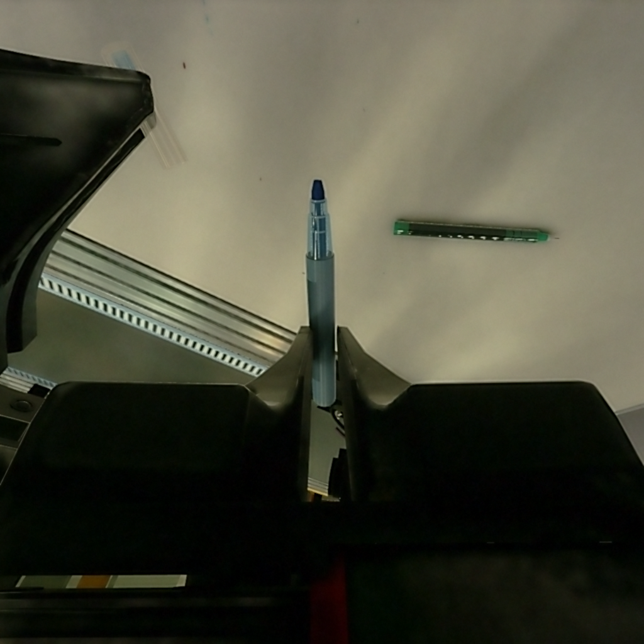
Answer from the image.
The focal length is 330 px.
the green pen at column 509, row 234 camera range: 25.3 centimeters.
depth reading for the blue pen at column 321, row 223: 11.5 centimeters.
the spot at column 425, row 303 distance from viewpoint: 33.2 centimeters.
